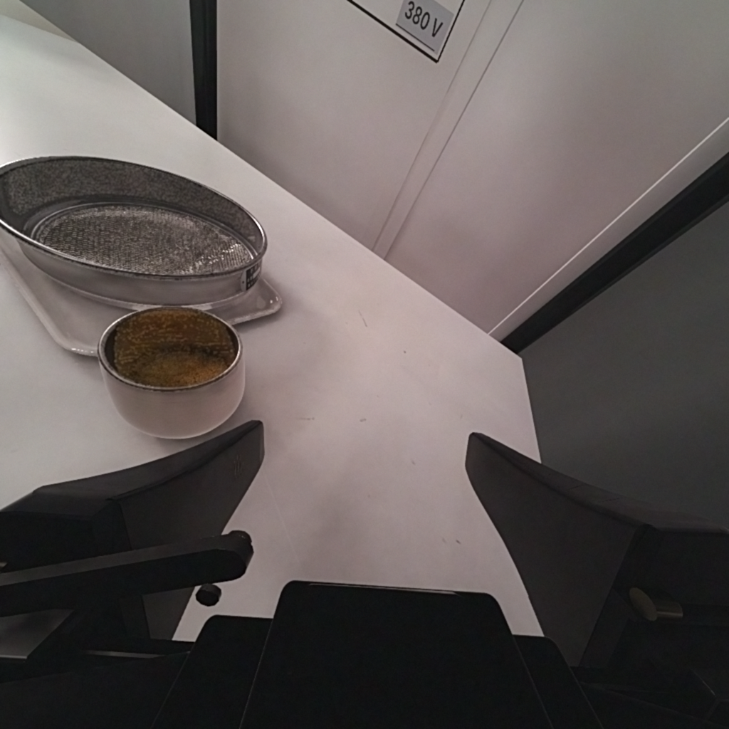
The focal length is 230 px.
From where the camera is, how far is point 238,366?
15.1 centimetres

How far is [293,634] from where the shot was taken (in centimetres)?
2.0

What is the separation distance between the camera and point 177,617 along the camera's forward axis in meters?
0.07

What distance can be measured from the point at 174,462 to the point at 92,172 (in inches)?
15.02

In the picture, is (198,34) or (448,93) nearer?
(448,93)

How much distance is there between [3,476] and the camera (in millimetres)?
129

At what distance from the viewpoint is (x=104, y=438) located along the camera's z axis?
156mm

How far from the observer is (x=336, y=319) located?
0.35m

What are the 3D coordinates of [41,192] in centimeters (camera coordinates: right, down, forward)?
(-31.1, -16.6, 22.3)

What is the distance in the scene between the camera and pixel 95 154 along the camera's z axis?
34.0 cm

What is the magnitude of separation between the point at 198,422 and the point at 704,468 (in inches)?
72.52

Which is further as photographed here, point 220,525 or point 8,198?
point 8,198

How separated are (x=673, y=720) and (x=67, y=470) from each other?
0.25 m

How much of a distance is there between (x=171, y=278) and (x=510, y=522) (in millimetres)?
276

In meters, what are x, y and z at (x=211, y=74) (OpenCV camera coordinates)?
(-0.568, -1.080, 0.861)

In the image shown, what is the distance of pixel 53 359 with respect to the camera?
171 millimetres

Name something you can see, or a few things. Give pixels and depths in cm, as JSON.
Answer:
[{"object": "silver sieve", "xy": [124, 186], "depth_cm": 27.6}]
